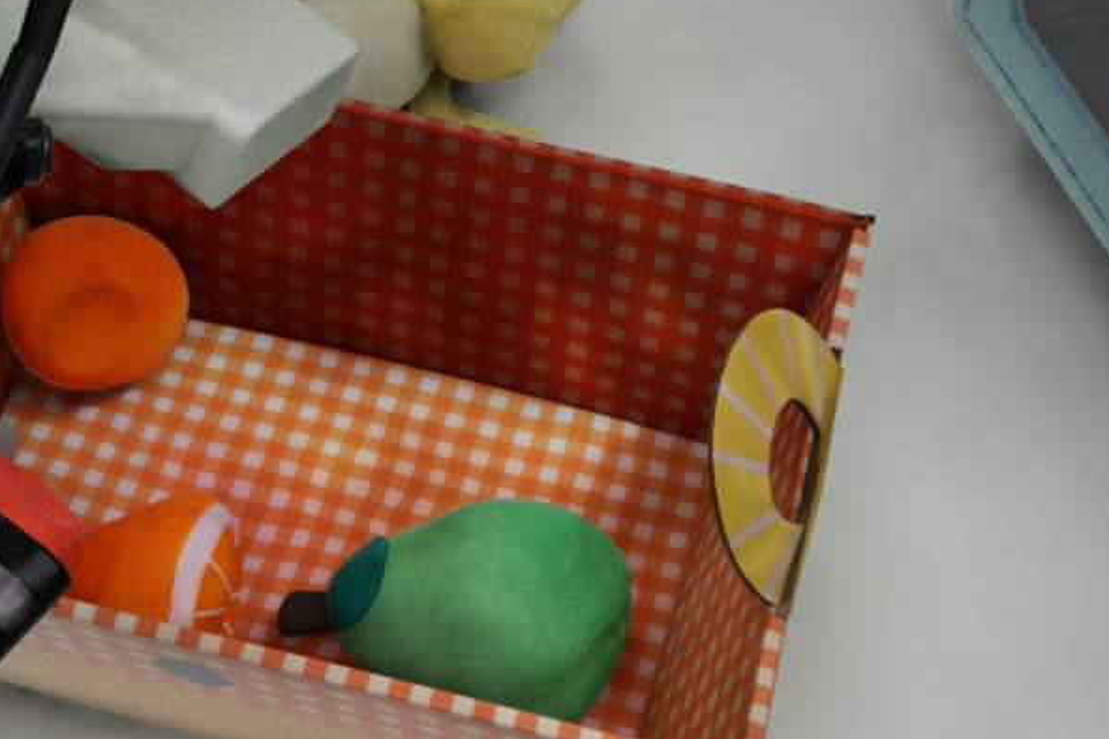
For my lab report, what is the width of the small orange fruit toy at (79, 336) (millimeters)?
54 millimeters
